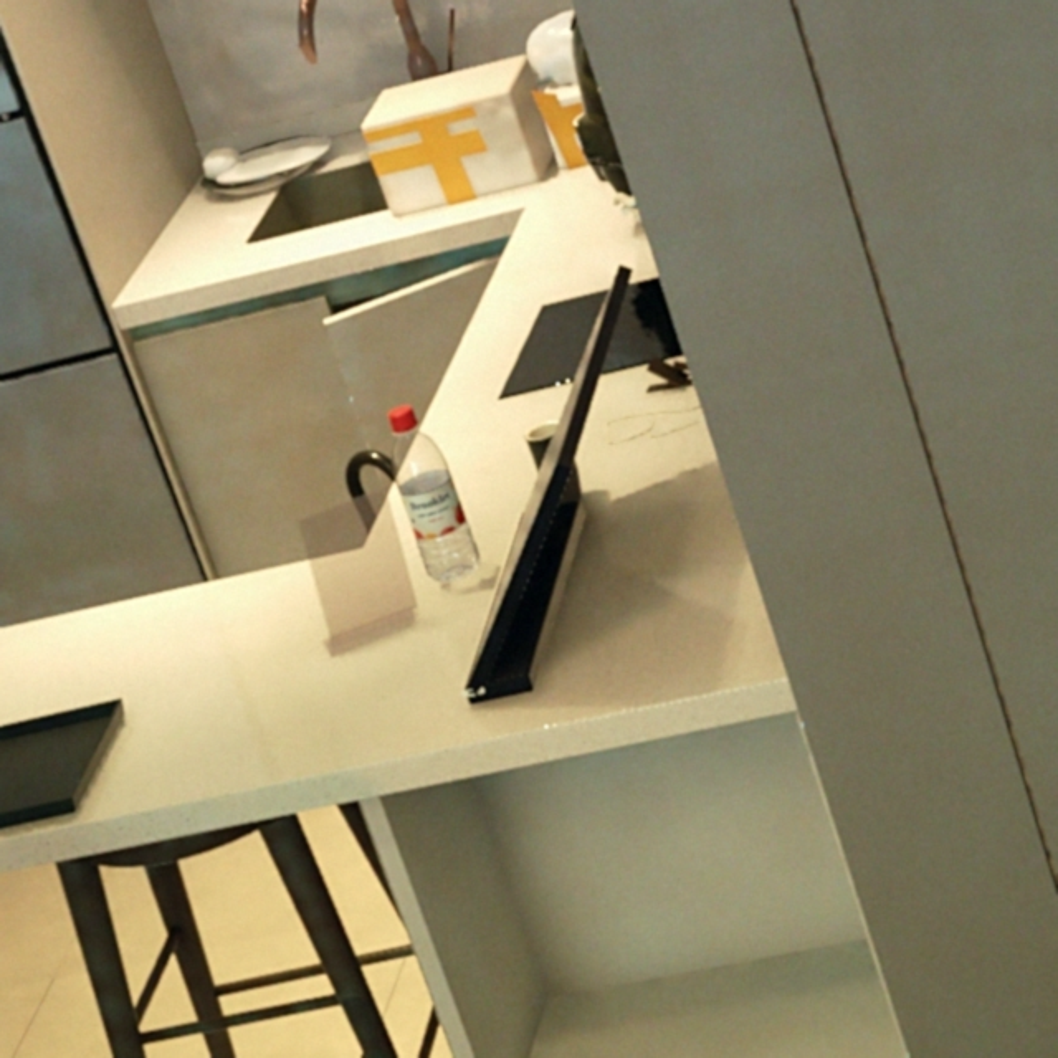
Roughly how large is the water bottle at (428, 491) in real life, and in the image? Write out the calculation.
Real span ≈ 18.1 cm
Opposite edges: (408, 431), (458, 579)
Span in pixels = √((458 - 408)² + (579 - 431)²) = 156 px
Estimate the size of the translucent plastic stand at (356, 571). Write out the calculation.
Real span ≈ 15.9 cm
Opposite edges: (338, 504), (375, 641)
Span in pixels = √((375 - 338)² + (641 - 504)²) = 142 px
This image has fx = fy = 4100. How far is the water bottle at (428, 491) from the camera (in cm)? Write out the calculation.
Depth = focal length · real span / span in pixels = 4100 · 18.1 / 156 = 475.7 cm
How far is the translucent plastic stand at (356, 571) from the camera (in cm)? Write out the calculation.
Depth = focal length · real span / span in pixels = 4100 · 15.9 / 142 = 459.1 cm
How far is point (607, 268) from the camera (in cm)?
547.1
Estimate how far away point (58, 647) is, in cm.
483.1
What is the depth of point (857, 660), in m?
4.072
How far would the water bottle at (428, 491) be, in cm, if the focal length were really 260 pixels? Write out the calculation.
Depth = focal length · real span / span in pixels = 260 · 18.1 / 156 = 30.2 cm
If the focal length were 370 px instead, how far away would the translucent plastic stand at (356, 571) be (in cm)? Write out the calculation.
Depth = focal length · real span / span in pixels = 370 · 15.9 / 142 = 41.4 cm
